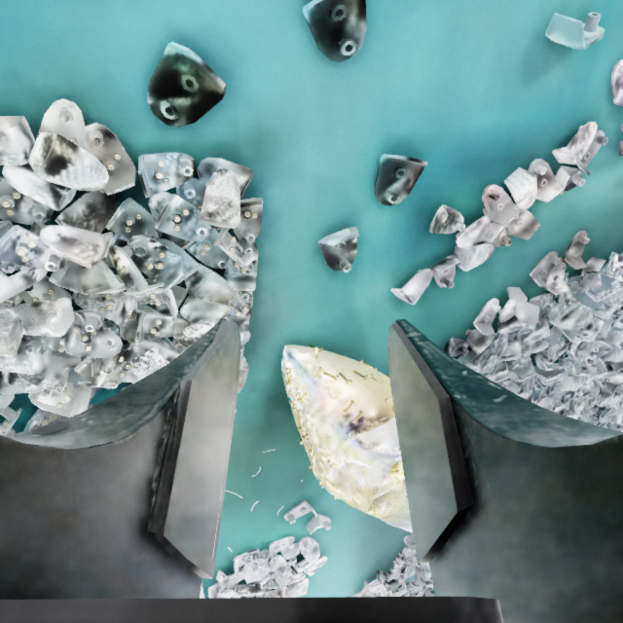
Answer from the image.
When the gray cap at pixel (497, 205) and the spot at (577, 552) are compared by distance to the camera, the closer is the spot at (577, 552).
Measured from the camera, the spot at (64, 294) is 244 millimetres away.
From where the picture was taken, the spot at (211, 168) is about 232 millimetres away.
From where the picture was taken, the spot at (233, 335) is about 141 millimetres away.
The spot at (143, 372) appears at a camera distance of 256 millimetres.
Weighing the spot at (300, 544) against the spot at (292, 438) for camera distance, the nearer is the spot at (292, 438).
